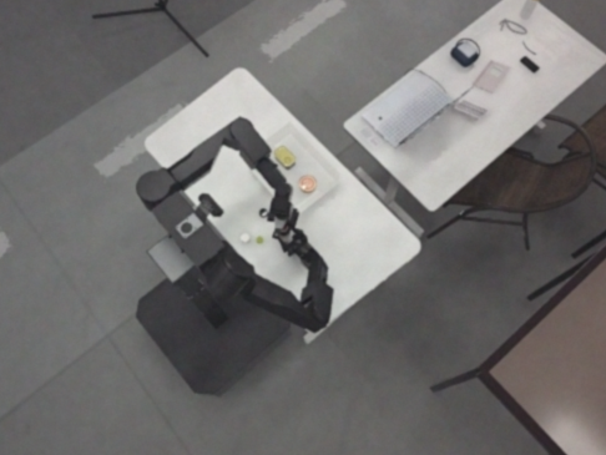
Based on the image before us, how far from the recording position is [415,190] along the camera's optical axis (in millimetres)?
2540

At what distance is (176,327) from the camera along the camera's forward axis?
2.754 meters

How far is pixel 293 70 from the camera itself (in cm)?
354.8

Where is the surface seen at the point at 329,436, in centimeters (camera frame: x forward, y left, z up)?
(279.0, -13.3, -104.1)

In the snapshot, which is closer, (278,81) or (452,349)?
(452,349)

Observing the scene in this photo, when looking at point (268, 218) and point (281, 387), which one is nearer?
point (268, 218)

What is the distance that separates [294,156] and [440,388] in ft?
4.249

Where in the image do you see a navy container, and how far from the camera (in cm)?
[463,52], 272.3 cm

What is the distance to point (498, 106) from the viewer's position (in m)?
2.685

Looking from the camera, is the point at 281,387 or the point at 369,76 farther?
the point at 369,76

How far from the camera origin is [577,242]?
122.90 inches

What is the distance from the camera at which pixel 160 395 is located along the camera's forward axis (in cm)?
287.1

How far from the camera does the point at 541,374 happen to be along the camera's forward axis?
2.015m

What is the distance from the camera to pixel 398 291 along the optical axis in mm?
3042

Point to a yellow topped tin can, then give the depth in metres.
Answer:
(283, 157), 2.432 metres

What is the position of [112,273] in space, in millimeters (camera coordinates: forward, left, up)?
(3102, 1053, -255)

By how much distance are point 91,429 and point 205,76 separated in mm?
2146

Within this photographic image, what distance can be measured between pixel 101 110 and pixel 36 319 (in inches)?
51.87

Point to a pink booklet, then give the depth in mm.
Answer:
(491,69), 2752 mm

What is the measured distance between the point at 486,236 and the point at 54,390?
8.062ft
